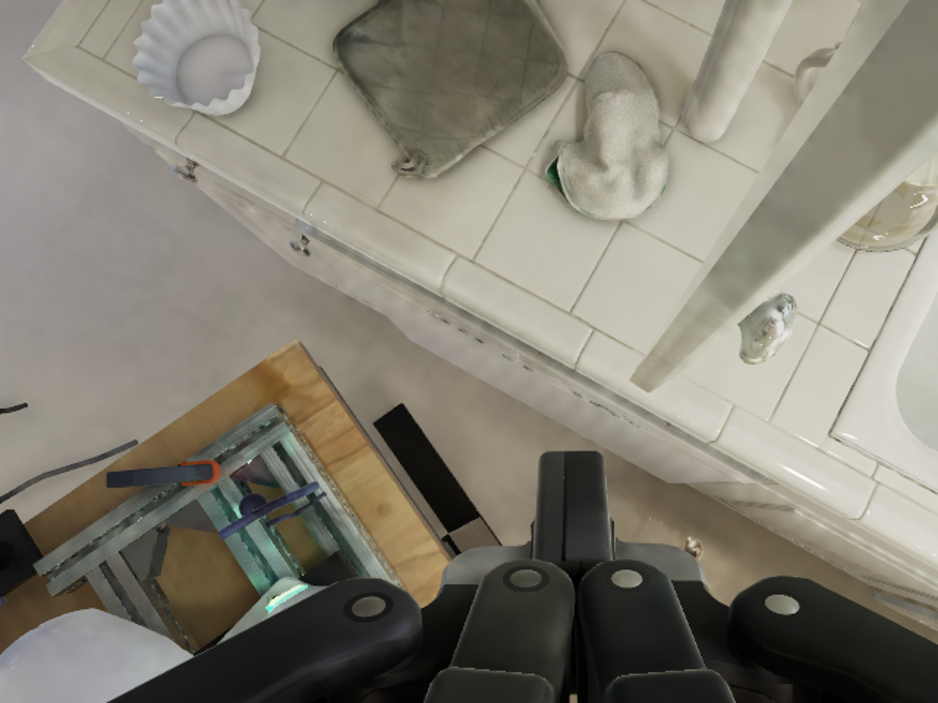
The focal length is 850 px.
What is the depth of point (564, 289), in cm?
85.3
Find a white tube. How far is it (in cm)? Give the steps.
Location: (740, 63)
Edges: (706, 50), (754, 74)
Size in pixels = √((754 - 706)² + (74 - 50)²) = 54 px
True size ≈ 4.7 cm
Distance from the camera = focal length × true size / size in pixels = 850 × 4.7 / 54 = 74.0 cm
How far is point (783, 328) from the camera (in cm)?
30.5
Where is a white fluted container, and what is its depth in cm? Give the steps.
Location: (181, 69)
Edges: (133, 57), (259, 57)
Size in pixels = 259 - 133 = 126 px
True size ≈ 12.7 cm
Distance from the camera = focal length × true size / size in pixels = 850 × 12.7 / 126 = 85.7 cm
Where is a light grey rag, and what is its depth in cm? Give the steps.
Location: (622, 132)
Edges: (586, 215), (650, 79)
Size in pixels = √((650 - 586)² + (215 - 79)²) = 150 px
True size ≈ 16.1 cm
Distance from the camera = focal length × true size / size in pixels = 850 × 16.1 / 150 = 91.2 cm
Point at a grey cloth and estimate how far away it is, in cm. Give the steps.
Location: (474, 63)
Edges: (371, 111), (540, 10)
Size in pixels = √((540 - 371)² + (111 - 10)²) = 197 px
True size ≈ 20.6 cm
Distance from the camera = focal length × true size / size in pixels = 850 × 20.6 / 197 = 88.9 cm
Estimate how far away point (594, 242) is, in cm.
86.1
